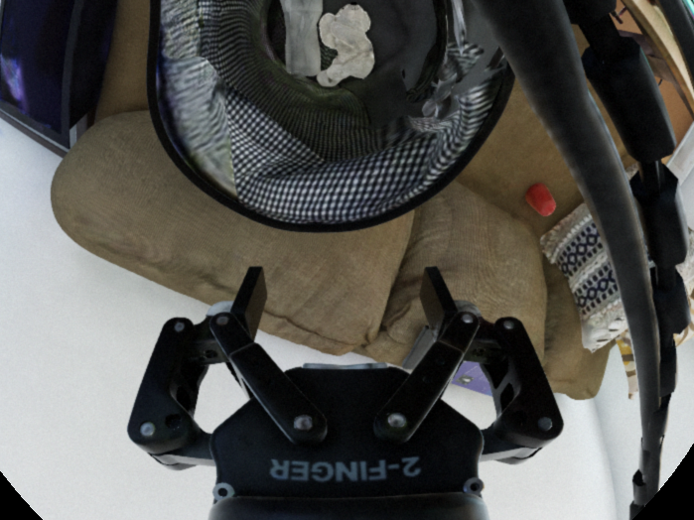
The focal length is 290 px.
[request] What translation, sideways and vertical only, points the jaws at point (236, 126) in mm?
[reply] 115 mm to the left, 60 mm up.
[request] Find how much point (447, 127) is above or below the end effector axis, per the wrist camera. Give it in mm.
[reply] 69 mm up.
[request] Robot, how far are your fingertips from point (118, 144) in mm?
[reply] 439 mm.
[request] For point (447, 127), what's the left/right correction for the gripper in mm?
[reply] 90 mm to the right.
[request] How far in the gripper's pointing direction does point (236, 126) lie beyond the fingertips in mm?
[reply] 178 mm.
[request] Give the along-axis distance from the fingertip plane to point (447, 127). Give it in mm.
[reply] 103 mm.
